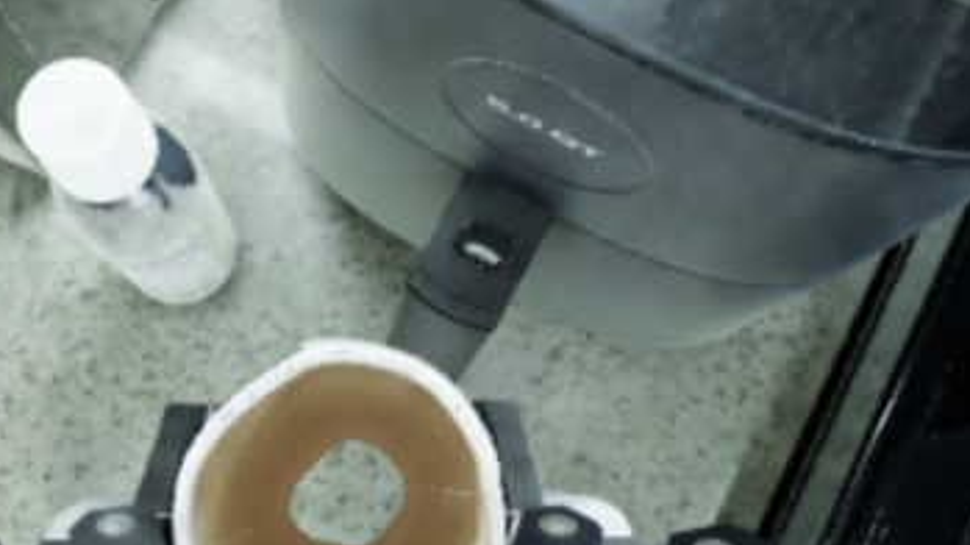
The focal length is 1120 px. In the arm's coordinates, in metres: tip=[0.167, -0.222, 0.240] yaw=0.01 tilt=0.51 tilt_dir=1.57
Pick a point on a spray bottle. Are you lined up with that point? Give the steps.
Spray bottle: at (173, 254)
Where the gripper would land: (353, 468)
Error right in the picture ≈ -0.068 m
Error up in the picture ≈ 0.079 m
Picture right, in the arm's axes = (cos(yaw), sin(yaw)) = (cos(0.01), sin(0.01)) = (1.000, 0.010)
Picture up, in the arm's axes = (-sin(yaw), cos(yaw)) = (-0.010, 1.000)
Move = error right × picture right + error up × picture up = -0.068 × (1.000, 0.010) + 0.079 × (-0.010, 1.000) = (-0.069, 0.078) m
Target = tip + move = (0.167, -0.222) + (-0.069, 0.078) = (0.098, -0.144) m
Distance to move = √((-0.069)² + 0.078²) = 0.104 m
Lined up (within 0.02 m)? 0.104 ≥ 0.02, so no
